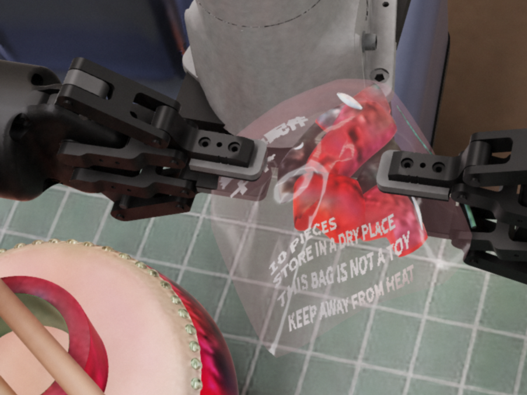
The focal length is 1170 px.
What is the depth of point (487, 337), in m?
0.88
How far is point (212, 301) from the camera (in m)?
0.91
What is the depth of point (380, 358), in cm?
87.9
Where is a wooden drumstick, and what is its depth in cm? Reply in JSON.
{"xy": [93, 394], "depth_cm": 67.4}
